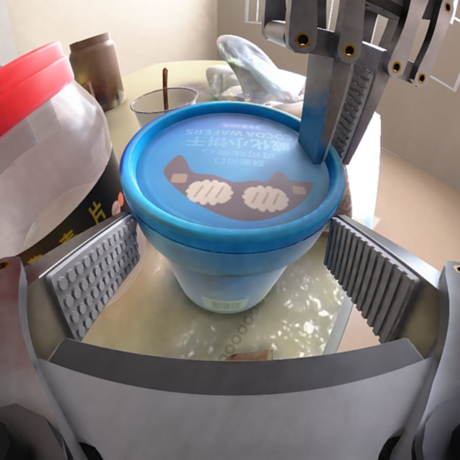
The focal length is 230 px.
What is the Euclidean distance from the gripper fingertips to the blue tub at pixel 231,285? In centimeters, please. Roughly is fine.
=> The fingertips are 4 cm from the blue tub at pixel 231,285.
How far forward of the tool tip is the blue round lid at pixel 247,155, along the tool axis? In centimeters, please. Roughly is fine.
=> 2 cm or so.
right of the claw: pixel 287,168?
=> yes
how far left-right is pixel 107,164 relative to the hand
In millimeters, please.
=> For pixel 107,164: 82 mm to the left.
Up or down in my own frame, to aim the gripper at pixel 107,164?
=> In gripper coordinates, the vertical direction toward pixel 107,164 is up.
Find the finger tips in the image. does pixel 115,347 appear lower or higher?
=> Pixel 115,347 is lower in the image.
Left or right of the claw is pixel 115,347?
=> I'm going with left.
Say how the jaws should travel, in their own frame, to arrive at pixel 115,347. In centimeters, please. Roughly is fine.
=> Using the gripper's own axes, the move from the fingertips to pixel 115,347 is 10 cm to the left, 12 cm down and 2 cm forward.
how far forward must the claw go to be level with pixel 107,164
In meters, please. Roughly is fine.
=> Still 0.04 m.
